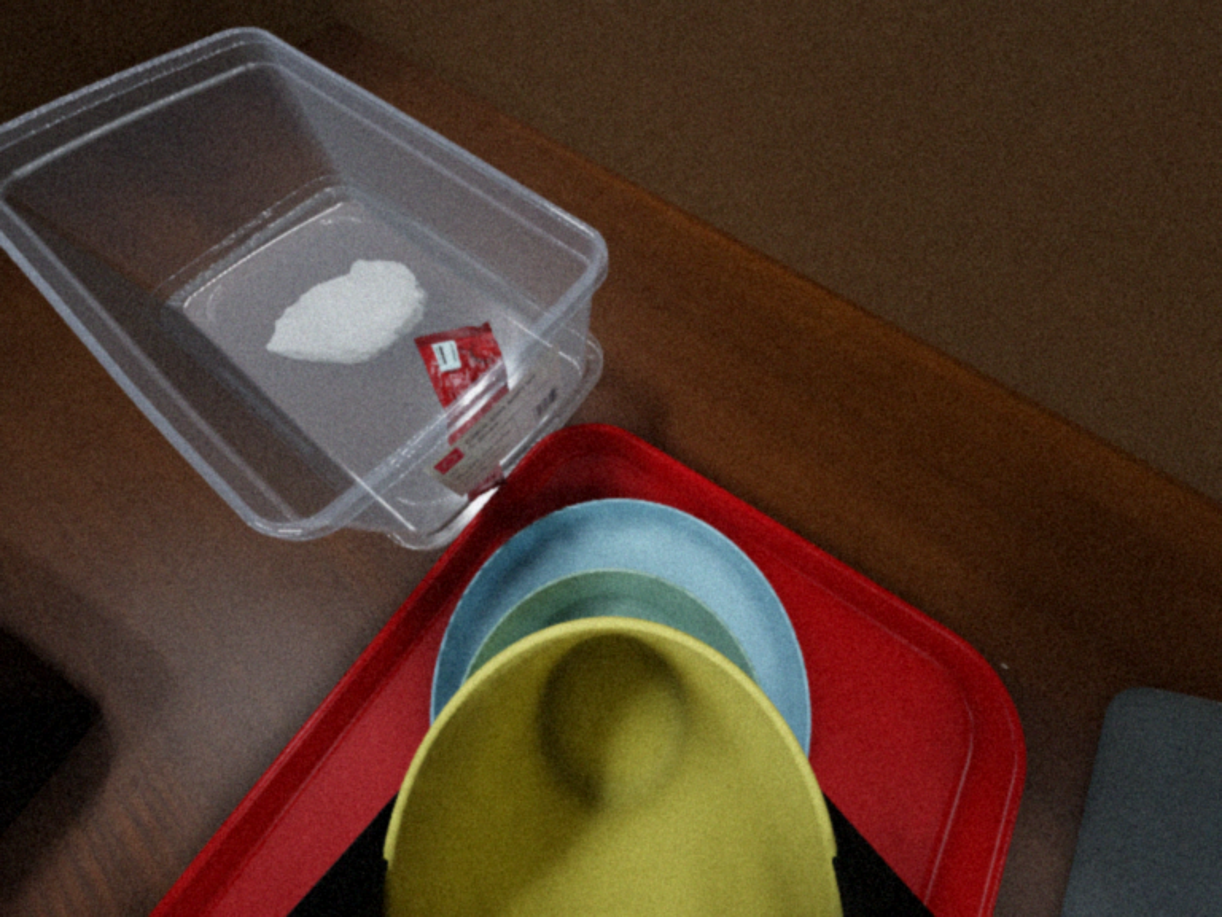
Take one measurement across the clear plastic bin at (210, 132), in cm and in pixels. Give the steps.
Physical size: about 33.0 cm
Opposite edges: (127, 68), (506, 466)
Apparent size = sqrt((506 - 127)^2 + (466 - 68)^2) = 550 px
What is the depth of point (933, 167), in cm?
21.6
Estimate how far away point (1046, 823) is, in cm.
18.9
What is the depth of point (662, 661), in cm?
14.2
